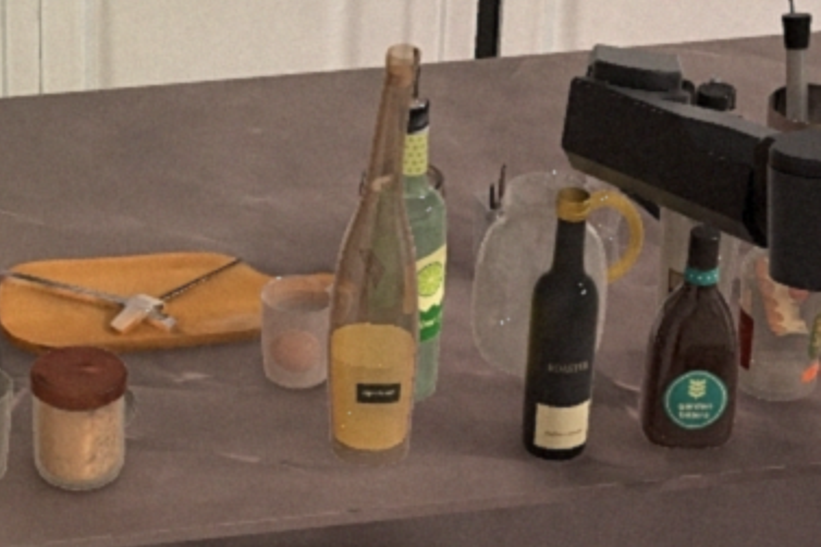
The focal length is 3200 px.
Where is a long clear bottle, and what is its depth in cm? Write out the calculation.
Position in the image: (384, 356)
Edge pixels: (338, 254), (415, 255)
Size in pixels = sqrt((415 - 338)^2 + (255 - 254)^2) = 77 px
True size: about 7.1 cm
Distance from the camera = focal length * true size / size in pixels = 3200 * 7.1 / 77 = 295.1 cm
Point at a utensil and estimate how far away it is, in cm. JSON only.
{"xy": [144, 310], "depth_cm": 320.4}
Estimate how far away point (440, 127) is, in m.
3.613
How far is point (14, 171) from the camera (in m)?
3.523
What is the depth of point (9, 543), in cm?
290.6
